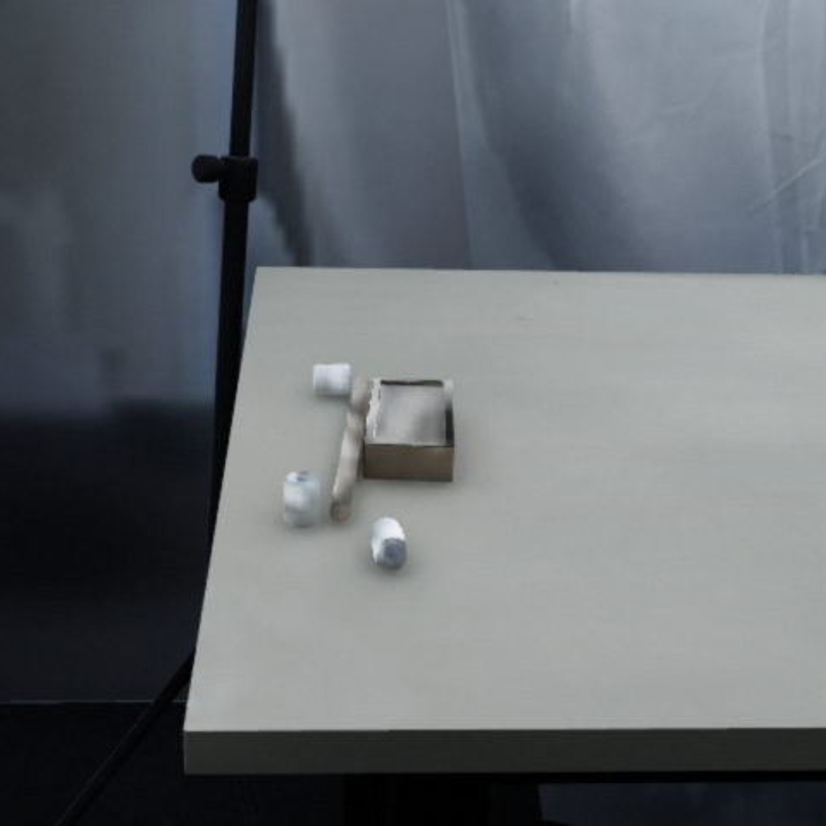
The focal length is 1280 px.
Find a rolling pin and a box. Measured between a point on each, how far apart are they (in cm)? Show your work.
Rolling pin: at (338, 510), depth ~ 60.0 cm
Box: at (425, 437), depth ~ 66.2 cm
Difference across the image ~ 5.5 cm
Depth difference = 66.2 - 60.0 = 6.2 cm
Straight-line distance = sqrt(difference across the image**2 + depth difference**2) = sqrt(5.5**2 + 6.2**2) = 8.3 cm
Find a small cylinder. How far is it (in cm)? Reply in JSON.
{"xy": [391, 532], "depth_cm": 55.2}
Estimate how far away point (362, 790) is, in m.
1.151
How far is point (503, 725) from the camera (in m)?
0.446
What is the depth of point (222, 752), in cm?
44.2
